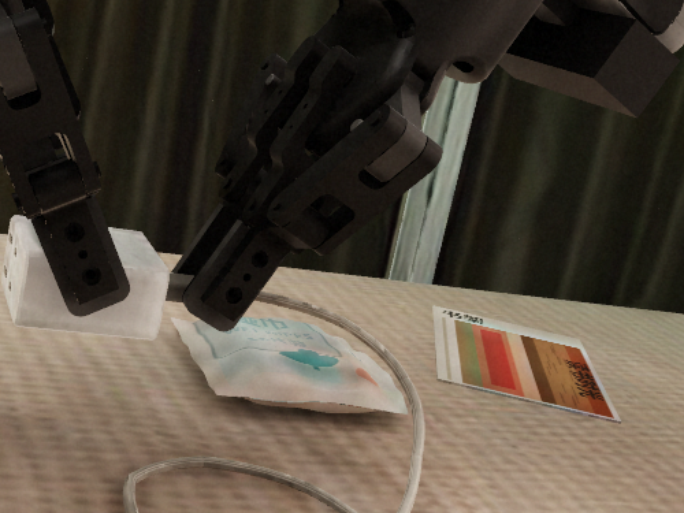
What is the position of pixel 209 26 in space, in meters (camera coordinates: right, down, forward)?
(-0.090, -0.156, 0.800)

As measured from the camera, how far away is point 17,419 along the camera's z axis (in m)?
0.434

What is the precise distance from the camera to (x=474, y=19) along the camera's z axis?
402mm

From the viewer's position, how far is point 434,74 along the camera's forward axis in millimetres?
402

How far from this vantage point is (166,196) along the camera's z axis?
2.709 feet

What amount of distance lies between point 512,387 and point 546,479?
0.109m

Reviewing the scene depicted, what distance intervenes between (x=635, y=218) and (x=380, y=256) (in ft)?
0.626

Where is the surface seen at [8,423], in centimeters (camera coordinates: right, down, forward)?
(-12.3, 6.2, 42.9)

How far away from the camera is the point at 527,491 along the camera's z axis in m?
0.479

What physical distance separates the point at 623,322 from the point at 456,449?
32.7 cm

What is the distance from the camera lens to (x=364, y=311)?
68.3 centimetres

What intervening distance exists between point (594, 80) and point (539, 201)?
1.557ft

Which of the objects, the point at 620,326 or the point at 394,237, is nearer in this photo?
the point at 620,326

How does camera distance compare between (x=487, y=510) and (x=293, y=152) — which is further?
(x=487, y=510)

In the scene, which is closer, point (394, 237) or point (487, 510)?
point (487, 510)

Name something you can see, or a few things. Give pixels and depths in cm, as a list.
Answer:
- white cable (324, 497): 42.4 cm
- striped card (554, 364): 66.0 cm

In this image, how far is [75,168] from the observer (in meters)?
0.348

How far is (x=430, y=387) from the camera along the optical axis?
0.577 meters
